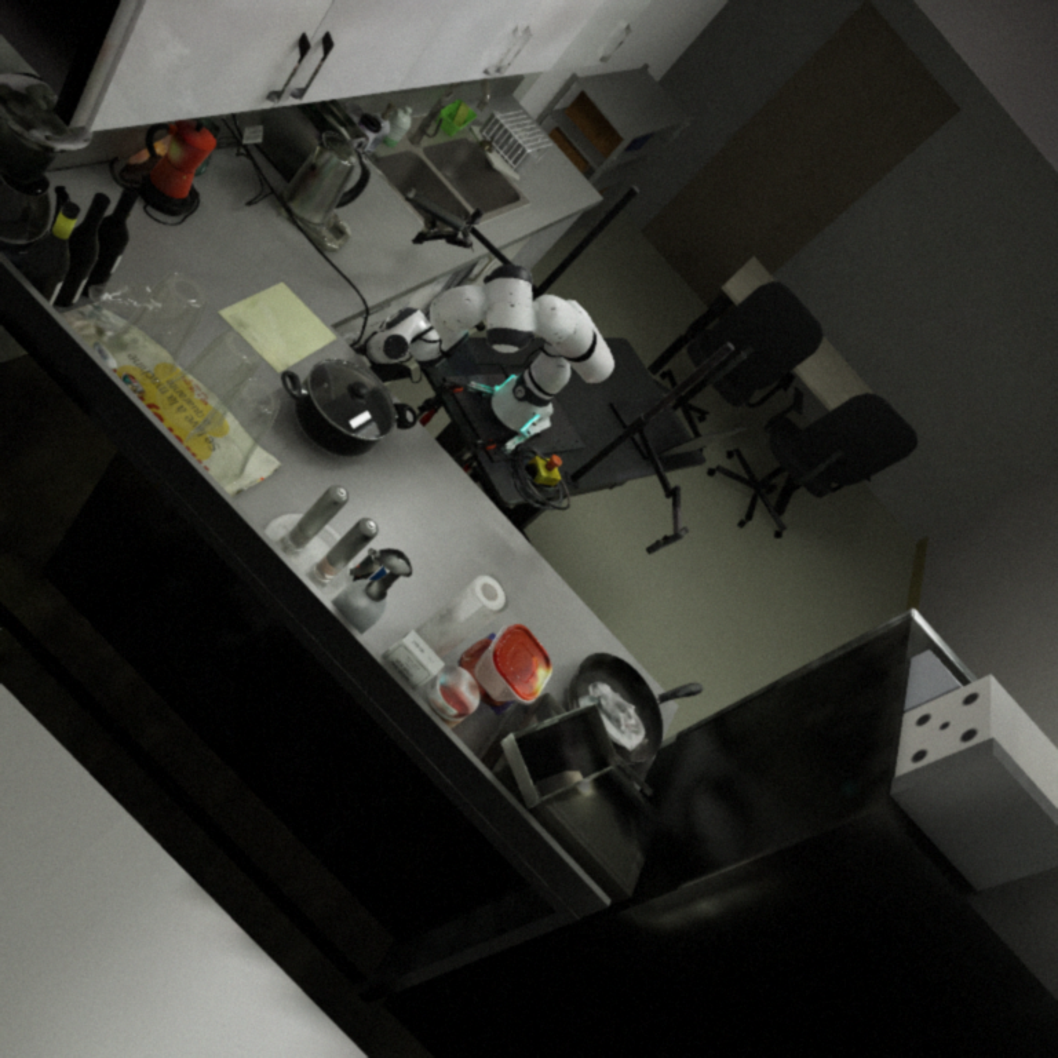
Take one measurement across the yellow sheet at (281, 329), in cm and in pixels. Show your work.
Actual span ≈ 21.0 cm
Edges: (249, 296), (307, 355)
Span in the image = √((307 - 249)² + (355 - 296)²) = 83 px
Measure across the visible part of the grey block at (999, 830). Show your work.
Actual span ≈ 24.9 cm
Edges: (936, 760), (1037, 871)
Span in the image = √((1037 - 936)² + (871 - 760)²) = 150 px
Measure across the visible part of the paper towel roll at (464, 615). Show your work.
Actual span ≈ 8.8 cm
Edges: (452, 599), (477, 630)
Span in the image = √((477 - 452)² + (630 - 599)²) = 40 px
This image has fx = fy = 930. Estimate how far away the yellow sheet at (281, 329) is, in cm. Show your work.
Distance from the camera = focal length × actual span / span in the image = 930 × 21.0 / 83 = 235.3 cm
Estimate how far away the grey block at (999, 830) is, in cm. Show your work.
Distance from the camera = focal length × actual span / span in the image = 930 × 24.9 / 150 = 154.4 cm
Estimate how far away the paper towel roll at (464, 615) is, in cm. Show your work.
Distance from the camera = focal length × actual span / span in the image = 930 × 8.8 / 40 = 204.6 cm
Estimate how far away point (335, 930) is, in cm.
255.7
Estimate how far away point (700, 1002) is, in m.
2.033
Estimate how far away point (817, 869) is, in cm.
172.6
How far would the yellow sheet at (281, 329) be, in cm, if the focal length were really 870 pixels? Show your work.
Distance from the camera = focal length × actual span / span in the image = 870 × 21.0 / 83 = 220.1 cm
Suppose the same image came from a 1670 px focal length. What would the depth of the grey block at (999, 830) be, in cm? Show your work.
Distance from the camera = focal length × actual span / span in the image = 1670 × 24.9 / 150 = 277.2 cm
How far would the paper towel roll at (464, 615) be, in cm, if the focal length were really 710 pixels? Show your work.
Distance from the camera = focal length × actual span / span in the image = 710 × 8.8 / 40 = 156.2 cm
